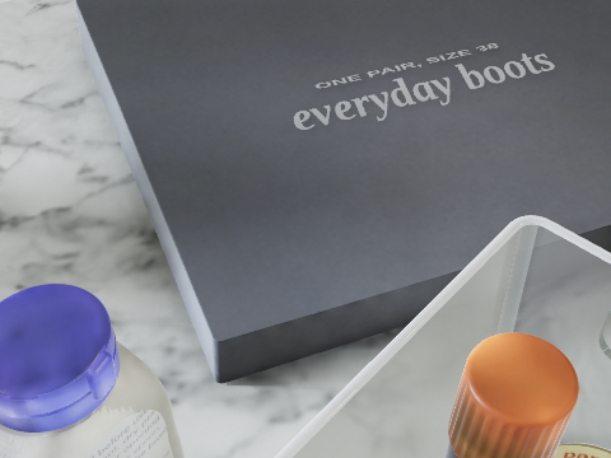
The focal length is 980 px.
Question: What's the depth to the surface at (x=115, y=303)? No need to be exact.
Answer: 45 centimetres

Question: How far is the surface at (x=32, y=336) from where the picture was taken? No need to be exact.
Answer: 27 centimetres

Question: Seen from the camera, which is farther off, the surface at (x=355, y=354) or the surface at (x=125, y=64)?
Answer: The surface at (x=125, y=64)

Question: How far from the camera would you say the surface at (x=351, y=56) is? No need to be exact.
Answer: 53 centimetres

Question: Find the distance between the surface at (x=125, y=15) and the camera. No need to be exact.
Answer: 55 centimetres

Question: Depth estimate for the surface at (x=36, y=379), please. No need to be exact.
Answer: 26 centimetres

Question: Could you work out the distance between the surface at (x=125, y=15) and the surface at (x=36, y=379)? No need to be exact.
Answer: 33 centimetres

